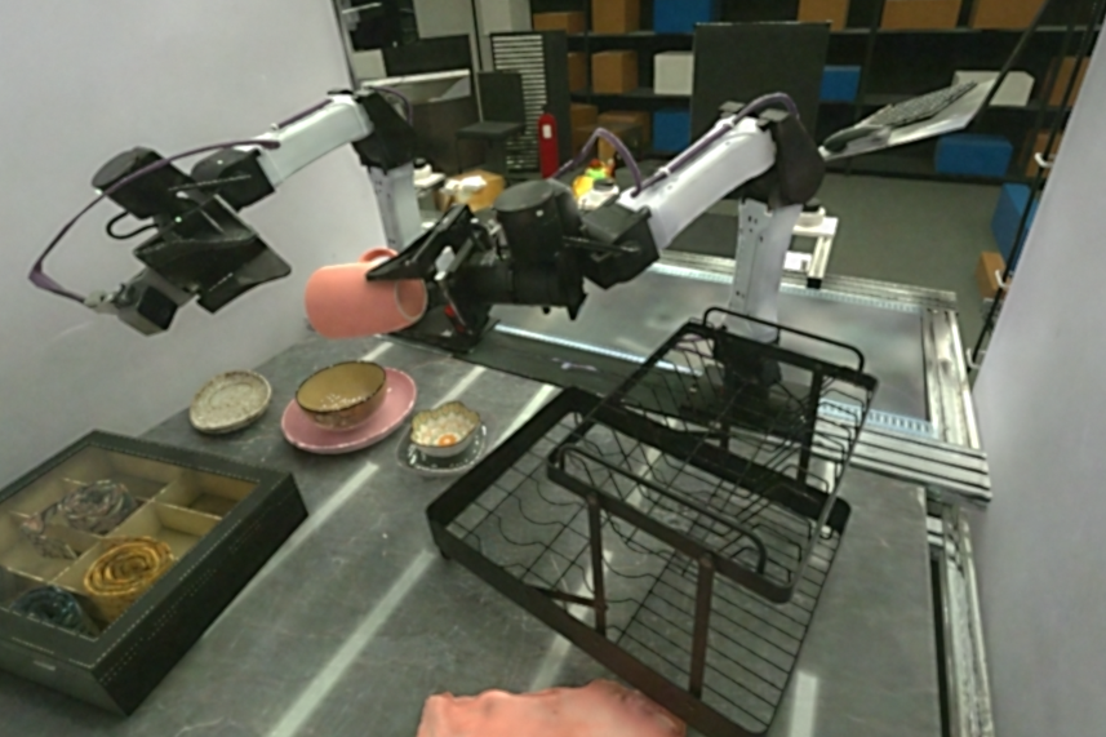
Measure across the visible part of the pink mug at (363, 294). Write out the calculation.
Real span ≈ 8.1 cm
Endpoints: (352, 263), (378, 334)
Apparent span = √((378 - 352)² + (334 - 263)²) = 76 px
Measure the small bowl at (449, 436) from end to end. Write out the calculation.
Real span ≈ 9.9 cm
Endpoints: (411, 441), (480, 417)
Apparent span = √((480 - 411)² + (441 - 417)²) = 73 px
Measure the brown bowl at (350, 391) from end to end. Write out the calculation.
Real span ≈ 13.3 cm
Endpoints: (295, 394), (386, 394)
Apparent span = 386 - 295 = 91 px
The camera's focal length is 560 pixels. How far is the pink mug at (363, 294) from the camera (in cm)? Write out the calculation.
Depth = focal length × real span / apparent span = 560 × 8.1 / 76 = 59.7 cm
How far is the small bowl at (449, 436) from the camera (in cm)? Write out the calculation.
Depth = focal length × real span / apparent span = 560 × 9.9 / 73 = 75.9 cm
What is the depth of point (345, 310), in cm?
58.3
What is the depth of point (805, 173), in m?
0.650
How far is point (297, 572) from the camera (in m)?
0.662
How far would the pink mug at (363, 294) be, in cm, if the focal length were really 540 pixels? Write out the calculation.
Depth = focal length × real span / apparent span = 540 × 8.1 / 76 = 57.6 cm
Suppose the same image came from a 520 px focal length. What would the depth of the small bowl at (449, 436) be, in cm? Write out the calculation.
Depth = focal length × real span / apparent span = 520 × 9.9 / 73 = 70.5 cm
